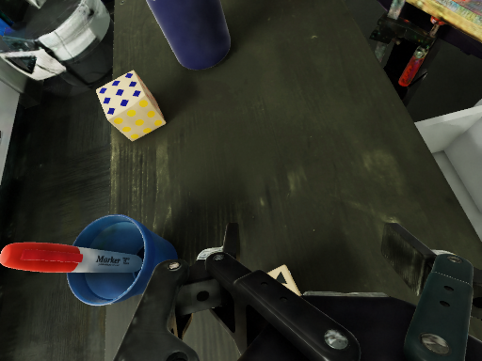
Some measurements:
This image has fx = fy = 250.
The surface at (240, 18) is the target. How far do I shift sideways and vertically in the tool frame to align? left by 62 mm / up by 219 mm
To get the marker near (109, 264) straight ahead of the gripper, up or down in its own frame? down
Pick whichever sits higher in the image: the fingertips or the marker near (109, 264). the fingertips
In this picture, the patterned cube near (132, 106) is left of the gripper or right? left
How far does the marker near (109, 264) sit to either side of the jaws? left by 172 mm
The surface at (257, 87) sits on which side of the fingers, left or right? left
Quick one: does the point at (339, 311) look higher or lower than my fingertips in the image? lower
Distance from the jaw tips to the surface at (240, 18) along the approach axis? 314 mm
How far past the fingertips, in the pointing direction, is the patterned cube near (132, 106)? 162 mm
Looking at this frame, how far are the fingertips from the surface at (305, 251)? 107 mm
